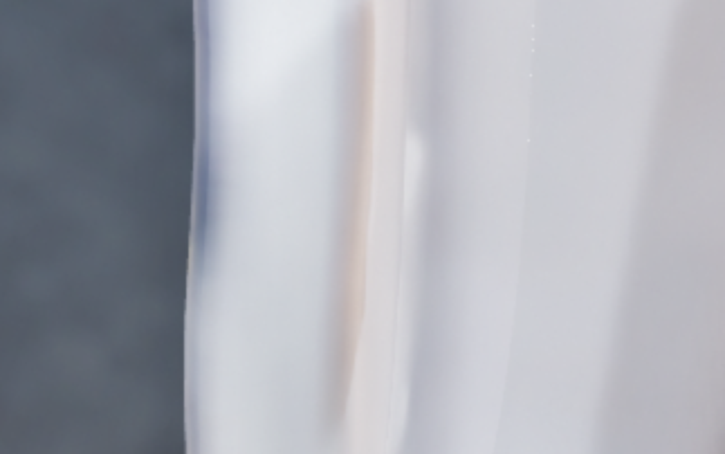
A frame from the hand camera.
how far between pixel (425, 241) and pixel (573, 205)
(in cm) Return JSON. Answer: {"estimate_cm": 1.4}
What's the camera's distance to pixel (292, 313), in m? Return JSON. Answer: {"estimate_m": 0.112}
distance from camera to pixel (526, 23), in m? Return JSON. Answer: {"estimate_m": 0.153}
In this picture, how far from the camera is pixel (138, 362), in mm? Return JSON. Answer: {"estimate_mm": 166}
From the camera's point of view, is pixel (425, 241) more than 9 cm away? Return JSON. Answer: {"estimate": true}
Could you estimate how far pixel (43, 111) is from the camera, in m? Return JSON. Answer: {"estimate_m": 0.157}
